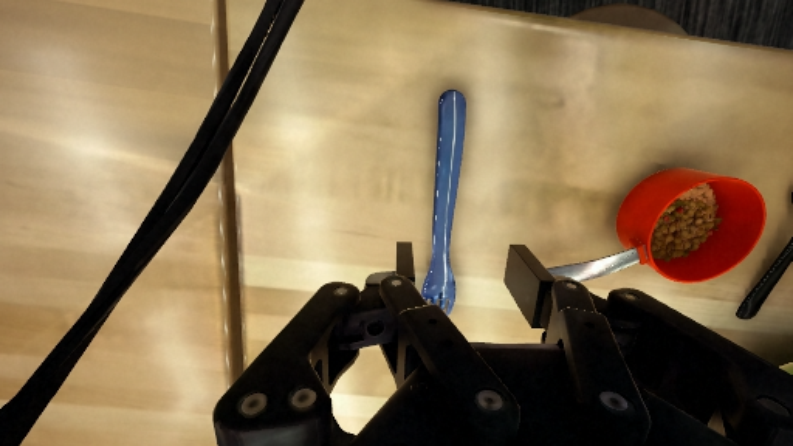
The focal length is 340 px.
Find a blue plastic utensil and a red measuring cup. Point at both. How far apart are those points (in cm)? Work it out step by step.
Blue plastic utensil: pixel (449, 116), depth ≈ 22.1 cm
Red measuring cup: pixel (634, 217), depth ≈ 23.5 cm
Offset in the image plane ≈ 14.3 cm
Depth offset = 23.5 - 22.1 = 1.4 cm
Distance = √(offset in the image plane² + depth offset²) = √(14.3² + 1.4²) = 14.4 cm
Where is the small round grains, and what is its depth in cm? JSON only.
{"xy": [710, 200], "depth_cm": 24.2}
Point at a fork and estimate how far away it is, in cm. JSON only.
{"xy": [762, 285], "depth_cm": 27.1}
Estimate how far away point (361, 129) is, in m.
0.231
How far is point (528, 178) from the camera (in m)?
0.244
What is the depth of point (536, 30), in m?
0.212
